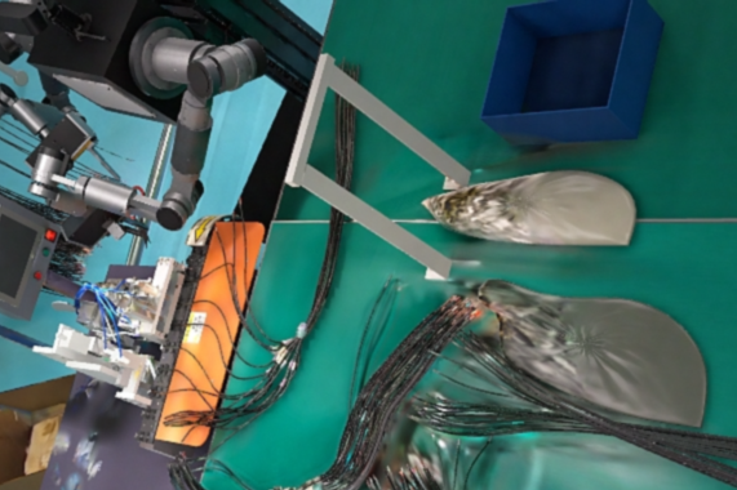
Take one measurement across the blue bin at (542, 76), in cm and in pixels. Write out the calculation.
Actual size ≈ 27.8 cm
Edge pixels: (490, 72), (652, 72)
Size in the image = 652 - 490 = 162 px
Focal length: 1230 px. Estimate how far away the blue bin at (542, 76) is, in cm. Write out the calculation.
Depth = focal length × actual size / size in the image = 1230 × 27.8 / 162 = 211.1 cm
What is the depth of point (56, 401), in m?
3.655
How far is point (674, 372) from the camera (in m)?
1.913
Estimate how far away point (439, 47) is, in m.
2.464
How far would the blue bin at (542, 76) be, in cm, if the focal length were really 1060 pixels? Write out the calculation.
Depth = focal length × actual size / size in the image = 1060 × 27.8 / 162 = 181.9 cm
